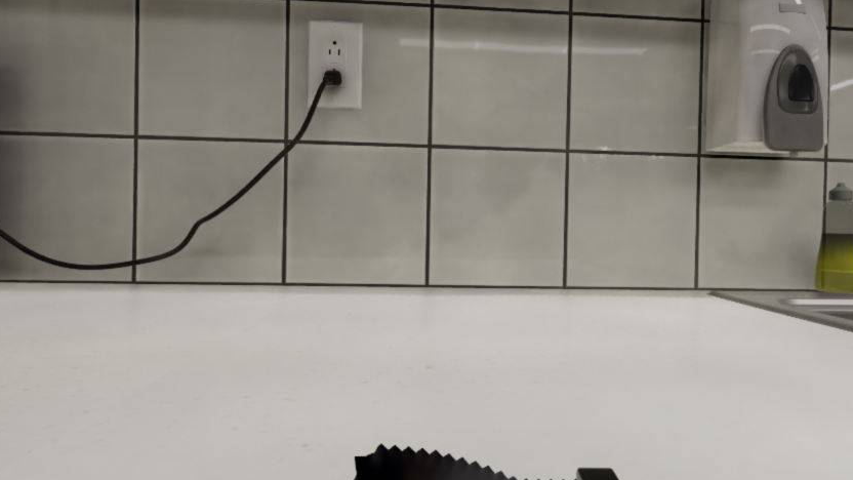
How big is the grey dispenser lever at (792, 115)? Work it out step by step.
Physical span ≈ 14.8 cm
Edges: (792, 44), (792, 156)
Apparent span = 156 − 44 = 112 px
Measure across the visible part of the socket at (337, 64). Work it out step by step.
Physical span ≈ 7.6 cm
Edges: (307, 64), (362, 65)
Apparent span = √((362 − 307)² + (65 − 64)²) = 55 px
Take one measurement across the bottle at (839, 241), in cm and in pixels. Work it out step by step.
Physical span ≈ 13.3 cm
Edges: (839, 200), (839, 293)
Apparent span = 293 − 200 = 93 px
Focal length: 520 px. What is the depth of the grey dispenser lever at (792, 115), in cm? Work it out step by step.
Depth = focal length × physical span ÷ apparent span = 520 × 14.8 ÷ 112 = 68.7 cm
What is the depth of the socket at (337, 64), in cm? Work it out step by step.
Depth = focal length × physical span ÷ apparent span = 520 × 7.6 ÷ 55 = 71.9 cm
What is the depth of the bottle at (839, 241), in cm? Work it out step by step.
Depth = focal length × physical span ÷ apparent span = 520 × 13.3 ÷ 93 = 74.4 cm
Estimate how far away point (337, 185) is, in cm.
73.6
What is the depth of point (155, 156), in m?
0.72
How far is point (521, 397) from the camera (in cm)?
27.9
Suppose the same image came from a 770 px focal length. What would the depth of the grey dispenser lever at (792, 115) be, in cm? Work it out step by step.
Depth = focal length × physical span ÷ apparent span = 770 × 14.8 ÷ 112 = 101.8 cm
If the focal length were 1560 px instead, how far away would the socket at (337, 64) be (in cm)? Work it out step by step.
Depth = focal length × physical span ÷ apparent span = 1560 × 7.6 ÷ 55 = 215.6 cm
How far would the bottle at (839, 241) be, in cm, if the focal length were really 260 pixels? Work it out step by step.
Depth = focal length × physical span ÷ apparent span = 260 × 13.3 ÷ 93 = 37.2 cm
